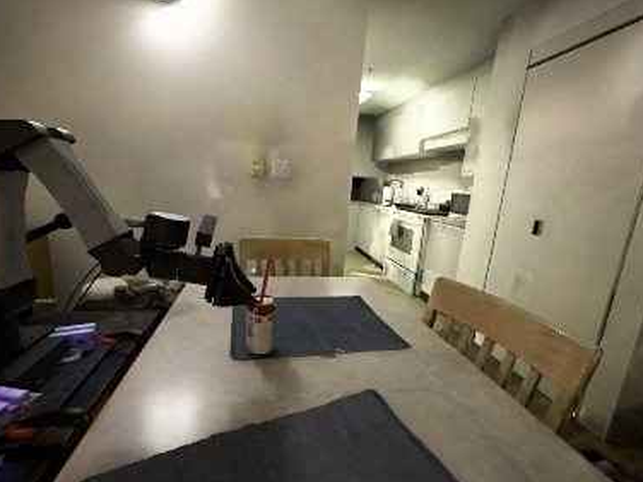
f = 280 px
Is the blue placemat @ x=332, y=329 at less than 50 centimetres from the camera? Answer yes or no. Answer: No.
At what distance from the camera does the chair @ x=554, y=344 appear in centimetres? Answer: Approximately 60.6 centimetres.
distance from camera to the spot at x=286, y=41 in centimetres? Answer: Approximately 173.0 centimetres.
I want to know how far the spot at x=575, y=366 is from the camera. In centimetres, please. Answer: Approximately 56.1 centimetres.
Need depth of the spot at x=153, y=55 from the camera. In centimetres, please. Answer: Approximately 159.4 centimetres.
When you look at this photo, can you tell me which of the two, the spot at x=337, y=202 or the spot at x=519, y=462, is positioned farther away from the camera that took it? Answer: The spot at x=337, y=202.
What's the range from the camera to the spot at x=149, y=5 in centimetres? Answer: Approximately 154.3 centimetres.
